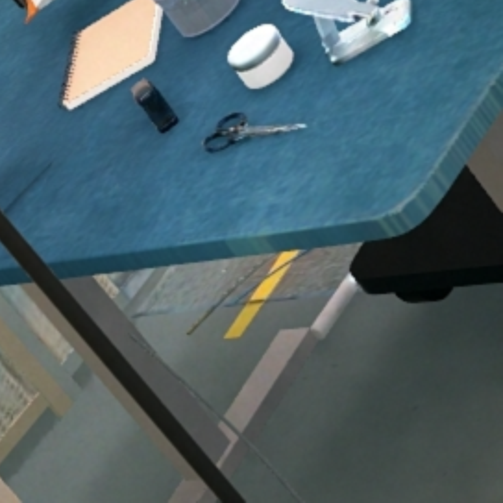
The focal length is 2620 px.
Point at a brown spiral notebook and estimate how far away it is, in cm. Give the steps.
Position in the image: (139, 30)
Edges: (63, 76), (160, 19)
Apparent size = sqrt((160 - 63)^2 + (76 - 19)^2) = 113 px
Actual size ≈ 15.8 cm
Depth = focal length * actual size / apparent size = 2620 * 15.8 / 113 = 366.3 cm
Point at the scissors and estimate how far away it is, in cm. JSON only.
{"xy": [241, 130], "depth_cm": 310.6}
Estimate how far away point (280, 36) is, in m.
3.17
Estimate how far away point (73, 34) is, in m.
3.67
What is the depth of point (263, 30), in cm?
318.4
